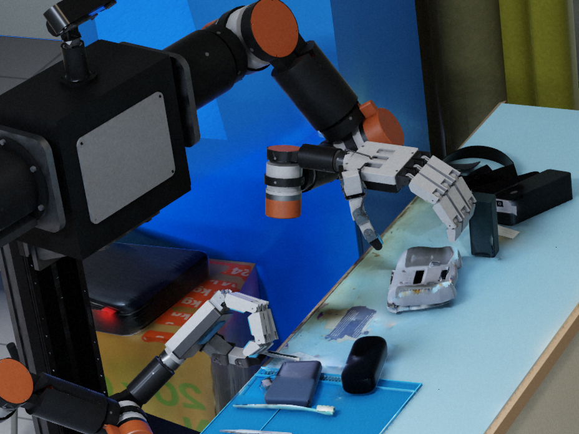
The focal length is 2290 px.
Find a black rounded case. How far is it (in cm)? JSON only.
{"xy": [352, 378], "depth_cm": 395.6}
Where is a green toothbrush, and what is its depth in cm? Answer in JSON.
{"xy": [319, 408], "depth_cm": 392.2}
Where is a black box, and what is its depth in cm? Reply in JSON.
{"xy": [562, 186], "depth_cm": 446.3}
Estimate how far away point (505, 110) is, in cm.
488.1
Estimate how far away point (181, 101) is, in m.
4.277
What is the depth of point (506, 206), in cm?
441.1
